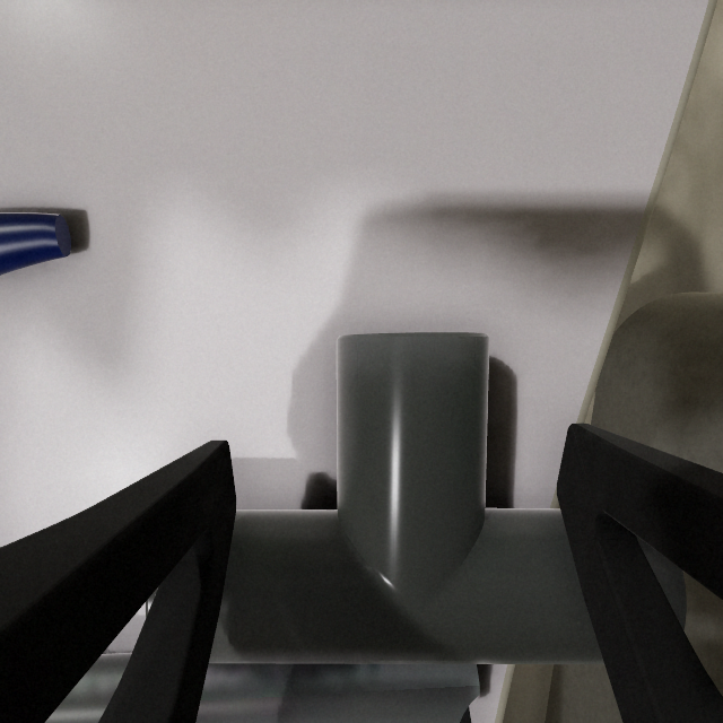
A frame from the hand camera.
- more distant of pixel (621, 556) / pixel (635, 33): Pixel (635, 33)
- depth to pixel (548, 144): 10.7 centimeters
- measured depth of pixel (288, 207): 10.8 centimeters
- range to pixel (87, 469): 11.5 centimeters
